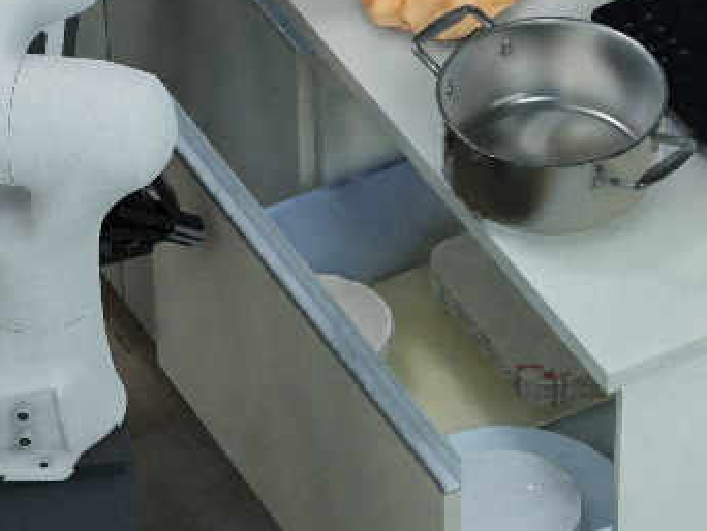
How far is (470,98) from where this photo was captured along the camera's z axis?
174.38 inches

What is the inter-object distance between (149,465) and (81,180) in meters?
1.493

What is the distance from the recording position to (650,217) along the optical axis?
435.2cm

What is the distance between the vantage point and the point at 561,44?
442.8cm

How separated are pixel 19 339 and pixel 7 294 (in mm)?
51

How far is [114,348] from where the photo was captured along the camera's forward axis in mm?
5510

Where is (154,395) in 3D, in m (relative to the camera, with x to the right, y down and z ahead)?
(-0.229, 0.150, 5.451)

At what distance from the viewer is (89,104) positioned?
12.736 feet

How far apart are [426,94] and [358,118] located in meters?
0.257

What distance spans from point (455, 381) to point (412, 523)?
462 millimetres

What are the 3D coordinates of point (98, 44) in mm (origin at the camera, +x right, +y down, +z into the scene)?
(-280, -243, 5197)

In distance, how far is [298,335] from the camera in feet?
14.497

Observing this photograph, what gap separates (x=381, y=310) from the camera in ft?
15.564

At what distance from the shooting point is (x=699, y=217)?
4351 millimetres
